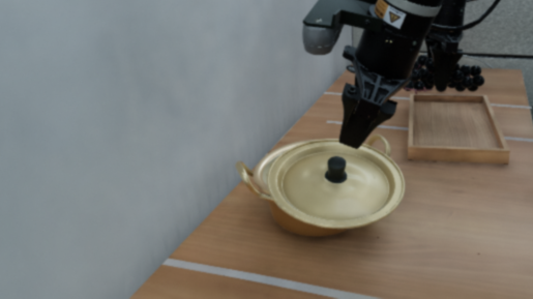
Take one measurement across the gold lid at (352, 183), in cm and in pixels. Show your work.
Physical size ≈ 16.8 cm
Edge pixels: (267, 183), (404, 183)
Size in pixels = 404 − 267 = 137 px
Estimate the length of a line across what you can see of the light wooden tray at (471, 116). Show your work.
Physical size ≈ 15.7 cm
Edge pixels: (408, 126), (500, 130)
Size in pixels = √((500 − 408)² + (130 − 126)²) = 92 px
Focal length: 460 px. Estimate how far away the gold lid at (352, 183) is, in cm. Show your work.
Depth = focal length × physical size / size in pixels = 460 × 16.8 / 137 = 56.4 cm
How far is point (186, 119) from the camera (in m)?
0.58
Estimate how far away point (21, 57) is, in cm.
36.1
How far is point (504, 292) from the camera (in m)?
0.49
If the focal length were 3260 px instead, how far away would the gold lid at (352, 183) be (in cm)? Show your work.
Depth = focal length × physical size / size in pixels = 3260 × 16.8 / 137 = 399.8 cm
